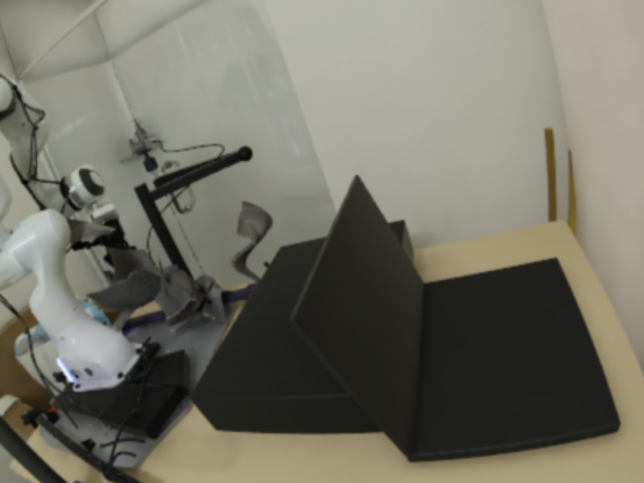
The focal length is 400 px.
nearer item, the laptop at pixel [370, 298] vs the point at [93, 296]: laptop at pixel [370, 298]
more distant of the point at [446, 90] / the point at [438, 347]: point at [446, 90]
camera depth of the point at [541, 22] (centimeters): 79
proximity winner the point at [480, 158] vs the point at [525, 350]: point at [525, 350]
the point at [403, 64] depth value (centimeters): 95
point-to-point distance the point at [525, 350]–the laptop at pixel [370, 298] (centimeters): 23
